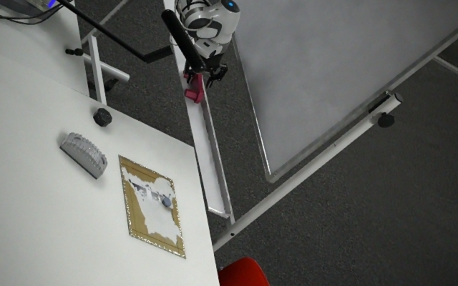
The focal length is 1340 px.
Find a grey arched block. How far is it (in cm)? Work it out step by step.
Location: (84, 159)
Edge pixels: (65, 136), (104, 170)
Apparent size = sqrt((104 - 65)**2 + (170 - 136)**2) = 52 px
Real size ~ 14.1 cm
Depth = focal length * real size / apparent size = 1340 * 14.1 / 52 = 363.3 cm
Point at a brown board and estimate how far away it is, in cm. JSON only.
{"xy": [151, 229], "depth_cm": 376.7}
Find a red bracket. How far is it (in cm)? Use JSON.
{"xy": [198, 80], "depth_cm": 449.4}
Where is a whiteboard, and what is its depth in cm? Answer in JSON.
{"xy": [351, 59], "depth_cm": 402.3}
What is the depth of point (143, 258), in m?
3.669
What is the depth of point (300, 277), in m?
5.665
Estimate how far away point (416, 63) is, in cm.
380.9
